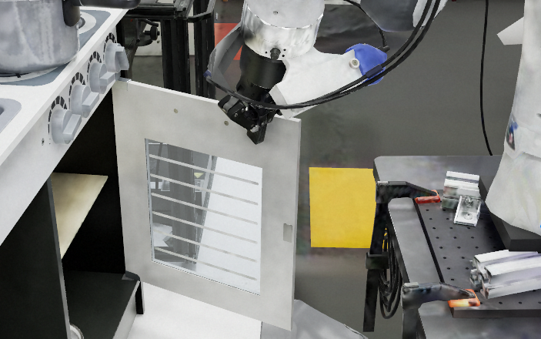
Estimate how far the spot at pixel (164, 8) lies from the spot at pixel (73, 60) in the physical scene. I need it in feet.
Answer:
About 1.1 feet.
Give me the range from the camera to the spot at pixel (437, 236). I need it in feet.
Answer:
Roughly 4.1 feet from the viewpoint.
I'd like the distance from the camera to the spot at pixel (473, 157). I need it in feet.
Answer:
About 4.9 feet.
how far away is the spot at pixel (530, 148) from the camera in this shot
I need it in feet.
Answer:
Looks like 3.6 feet.
From the spot at pixel (473, 157), how far is the spot at pixel (182, 57), in feet?
Answer:
My estimate is 1.7 feet.
How far does the spot at pixel (106, 196) sit from the spot at pixel (530, 148), in feet?
Answer:
Around 2.0 feet.
distance camera the spot at pixel (164, 8)
I need it in feet.
Answer:
4.3 feet.
Depth reading at the spot at pixel (106, 196), in feet?
Answer:
I'd say 4.3 feet.
